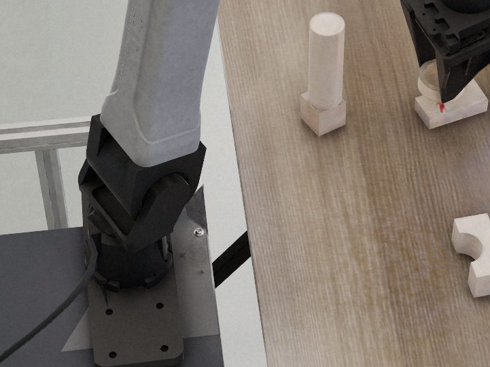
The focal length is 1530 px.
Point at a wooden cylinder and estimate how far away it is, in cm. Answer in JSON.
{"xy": [326, 62], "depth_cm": 132.1}
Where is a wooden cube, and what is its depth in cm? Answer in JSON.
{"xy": [316, 121], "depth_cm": 137.2}
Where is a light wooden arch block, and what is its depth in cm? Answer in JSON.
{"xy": [486, 252], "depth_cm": 126.2}
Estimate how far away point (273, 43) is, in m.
1.46
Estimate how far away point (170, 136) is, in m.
1.13
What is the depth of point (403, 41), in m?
1.47
